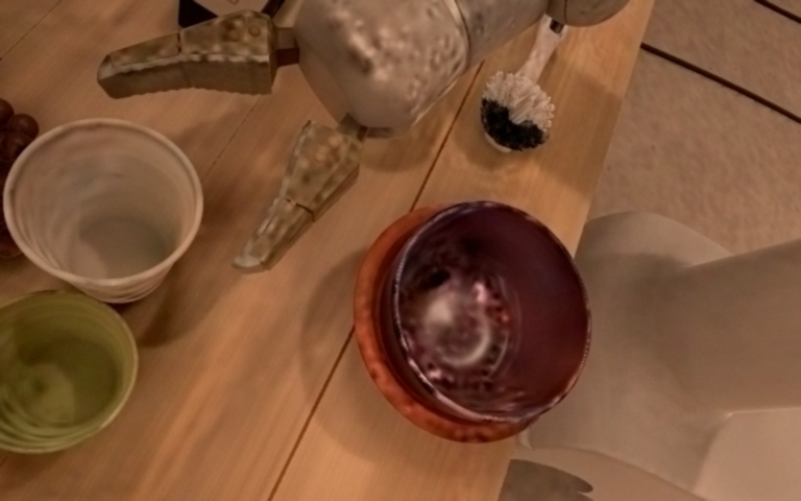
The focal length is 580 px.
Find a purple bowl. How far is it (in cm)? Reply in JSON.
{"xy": [465, 285], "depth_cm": 43.9}
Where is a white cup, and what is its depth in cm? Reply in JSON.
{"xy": [118, 190], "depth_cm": 35.1}
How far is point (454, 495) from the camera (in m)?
0.419
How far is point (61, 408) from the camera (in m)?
0.339
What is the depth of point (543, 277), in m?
0.421
